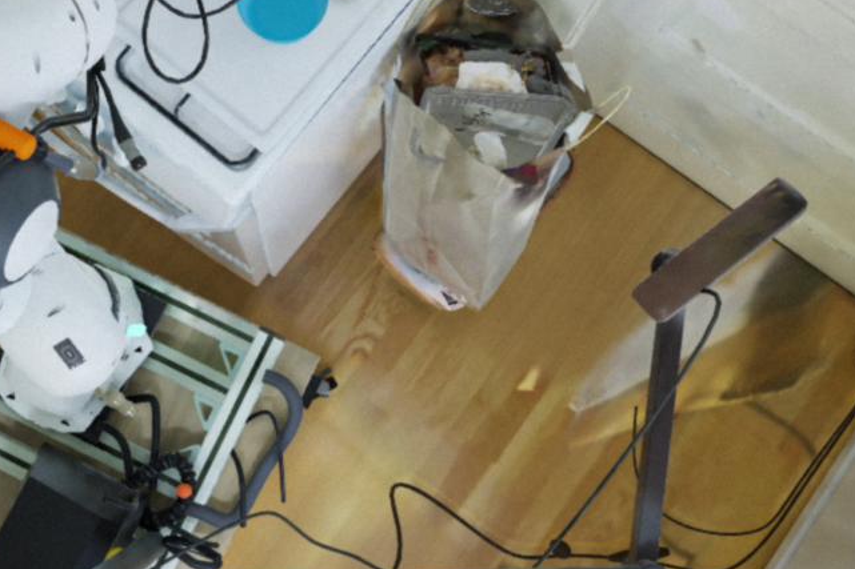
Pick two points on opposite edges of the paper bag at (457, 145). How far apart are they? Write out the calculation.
True span: about 43.7 cm
Opposite edges: (391, 243), (545, 16)
Apparent span = sqrt((545 - 391)^2 + (243 - 16)^2) = 274 px
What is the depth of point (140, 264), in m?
2.399
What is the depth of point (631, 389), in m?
2.356
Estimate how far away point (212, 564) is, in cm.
138.0
